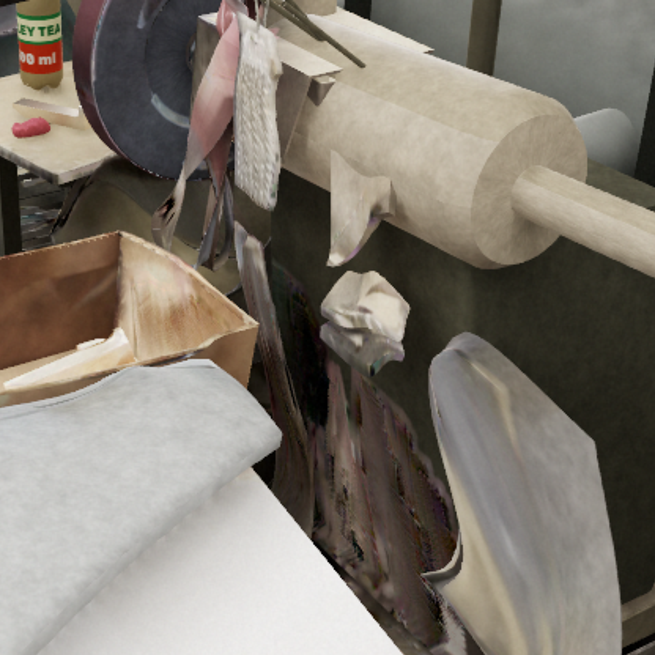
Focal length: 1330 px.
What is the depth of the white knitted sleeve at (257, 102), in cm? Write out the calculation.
True span ≈ 17.9 cm
Opposite edges: (254, 201), (260, 25)
Span in pixels = √((260 − 254)² + (201 − 25)²) = 176 px
Depth = focal length × true span / span in pixels = 1330 × 17.9 / 176 = 135.3 cm
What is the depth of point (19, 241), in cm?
215.0
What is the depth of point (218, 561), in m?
0.936
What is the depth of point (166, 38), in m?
1.563
